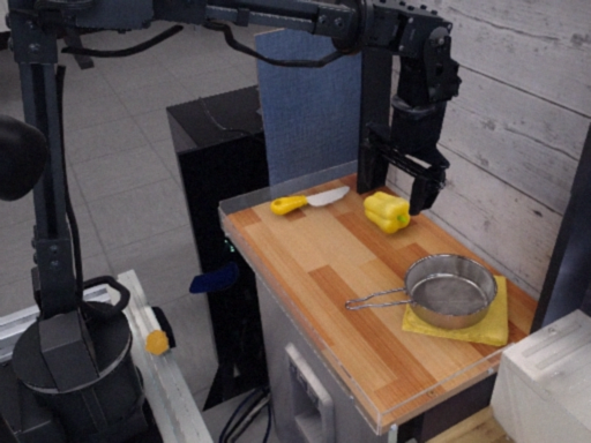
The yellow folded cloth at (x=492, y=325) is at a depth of 58cm.
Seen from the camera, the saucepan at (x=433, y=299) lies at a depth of 61cm.
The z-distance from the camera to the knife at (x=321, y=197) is 80cm.
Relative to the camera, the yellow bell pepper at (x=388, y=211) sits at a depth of 70cm.
